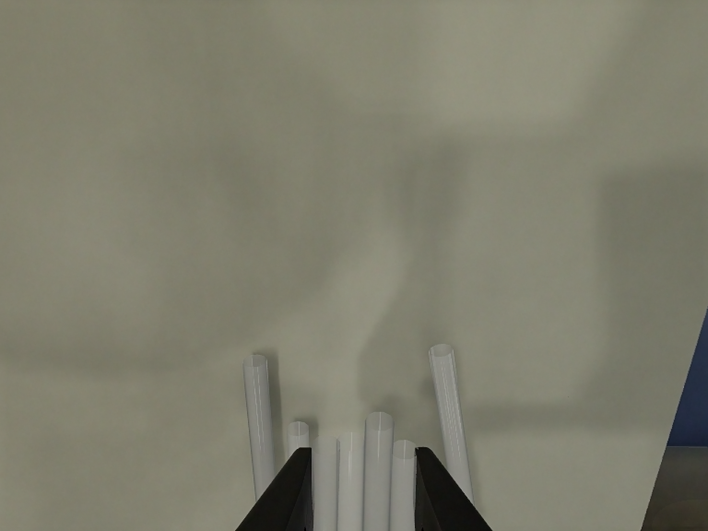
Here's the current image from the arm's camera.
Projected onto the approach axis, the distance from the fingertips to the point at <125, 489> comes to 2.2 cm.
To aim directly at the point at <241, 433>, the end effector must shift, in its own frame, down.
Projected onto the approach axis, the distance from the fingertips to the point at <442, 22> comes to 2.7 cm.
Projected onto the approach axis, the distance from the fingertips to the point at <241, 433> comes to 2.3 cm.
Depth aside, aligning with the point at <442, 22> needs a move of 1.5 cm right and 8.6 cm up.
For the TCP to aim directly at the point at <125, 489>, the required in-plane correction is 6.5 cm left and 3.0 cm down.
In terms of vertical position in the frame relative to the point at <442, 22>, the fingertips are further down.
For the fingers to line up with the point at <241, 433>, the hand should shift 3.2 cm left.
